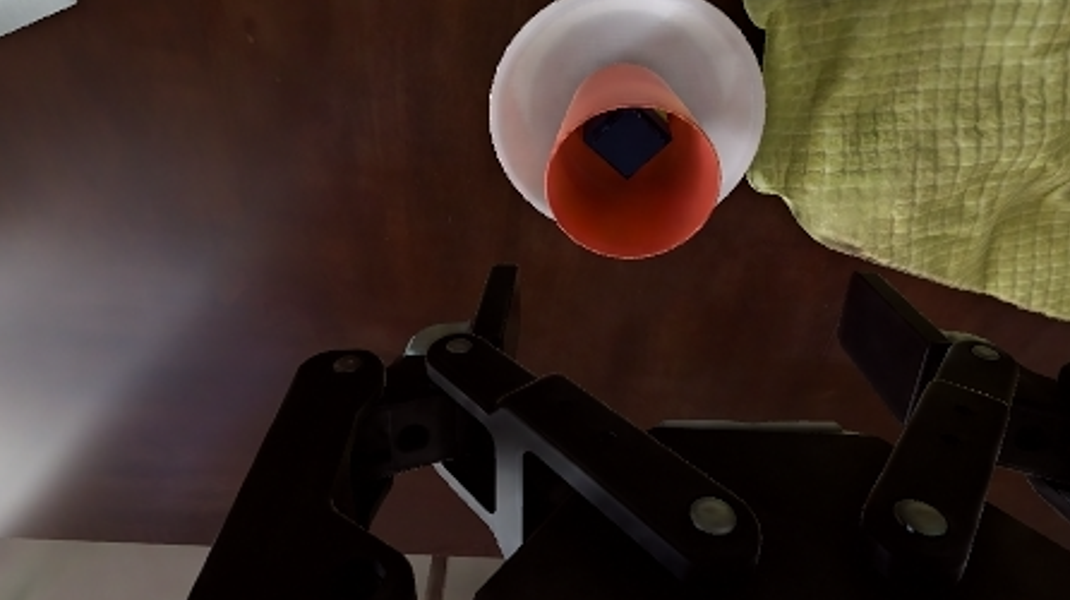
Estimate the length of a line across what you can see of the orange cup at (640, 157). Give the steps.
True span ≈ 8.0 cm
Opposite edges: (594, 251), (674, 92)
Span in the image = √((674 - 594)² + (251 - 92)²) = 178 px
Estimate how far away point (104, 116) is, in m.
0.339
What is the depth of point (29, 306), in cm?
41.0
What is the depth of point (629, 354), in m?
0.445
